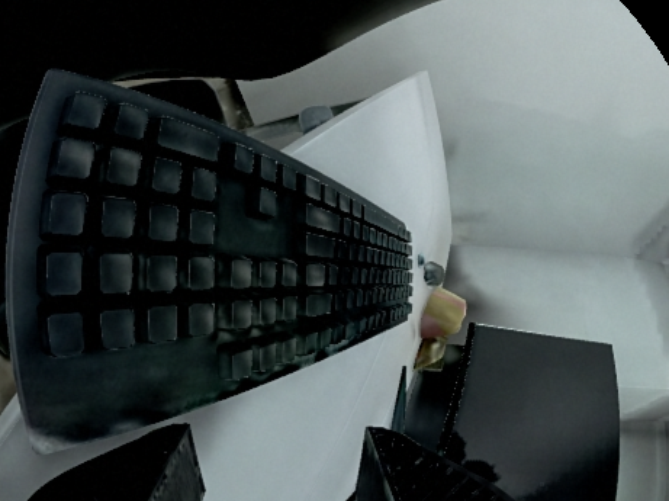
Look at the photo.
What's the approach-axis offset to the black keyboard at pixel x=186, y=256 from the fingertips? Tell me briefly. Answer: Looks like 53 mm.
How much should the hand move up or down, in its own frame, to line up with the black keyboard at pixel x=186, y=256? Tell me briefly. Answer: 54 mm up in the wrist view.
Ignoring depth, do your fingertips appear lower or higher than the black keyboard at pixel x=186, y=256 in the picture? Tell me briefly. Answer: The fingertips are lower in the picture.
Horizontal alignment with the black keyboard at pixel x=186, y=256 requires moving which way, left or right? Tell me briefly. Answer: Left!
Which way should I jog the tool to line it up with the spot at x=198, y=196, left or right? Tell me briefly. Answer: Left, that's it.
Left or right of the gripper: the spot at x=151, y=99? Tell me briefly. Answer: I'd say left.
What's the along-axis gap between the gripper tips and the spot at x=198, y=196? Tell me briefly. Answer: Roughly 59 mm ahead of the tips.
